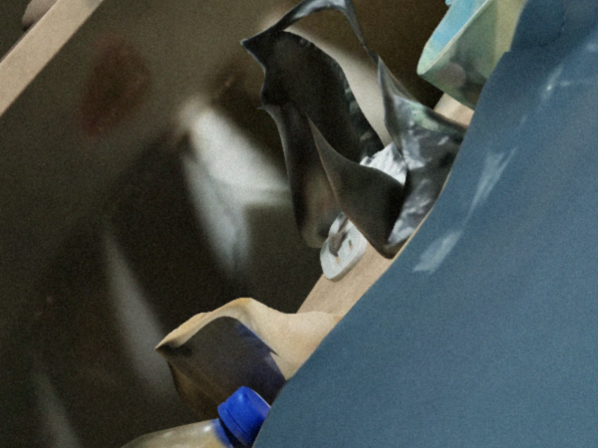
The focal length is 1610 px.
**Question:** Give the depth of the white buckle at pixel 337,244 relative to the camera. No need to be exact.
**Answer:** 1.03 m

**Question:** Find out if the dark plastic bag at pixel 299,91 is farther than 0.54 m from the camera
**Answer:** Yes

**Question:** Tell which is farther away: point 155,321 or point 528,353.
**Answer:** Point 155,321

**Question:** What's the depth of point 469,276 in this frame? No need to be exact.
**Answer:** 0.84 m

